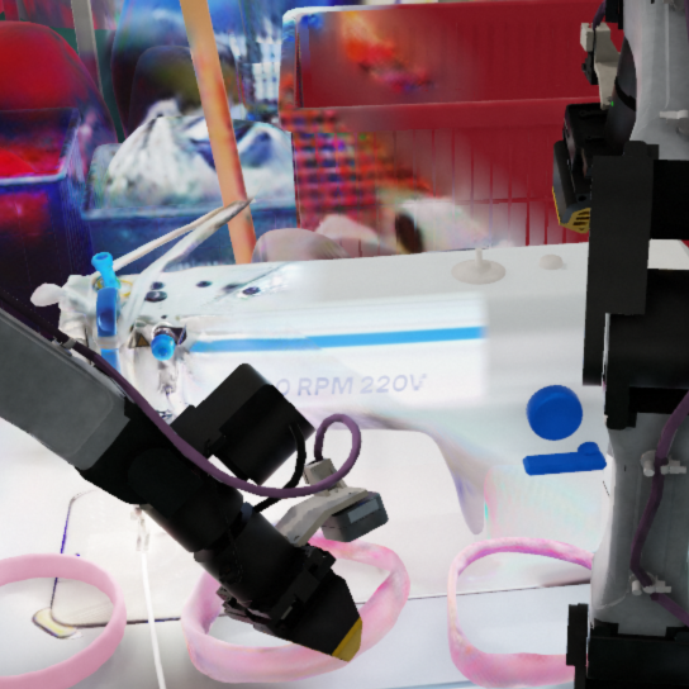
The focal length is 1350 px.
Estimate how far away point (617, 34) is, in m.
1.834
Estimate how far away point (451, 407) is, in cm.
107.3
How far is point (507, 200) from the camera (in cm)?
151.9
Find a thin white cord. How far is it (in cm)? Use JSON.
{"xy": [157, 652], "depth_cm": 104.8}
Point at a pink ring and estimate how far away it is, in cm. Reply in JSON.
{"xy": [490, 669], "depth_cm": 100.4}
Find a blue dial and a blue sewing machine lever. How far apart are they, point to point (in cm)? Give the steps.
Blue dial: at (560, 409), depth: about 105.8 cm
Blue sewing machine lever: at (587, 462), depth: about 109.7 cm
Difference across the image: about 5.1 cm
Depth difference = 109.7 - 105.8 = 3.9 cm
Distance = sqrt(difference across the image^2 + depth difference^2) = sqrt(5.1^2 + 3.9^2) = 6.4 cm
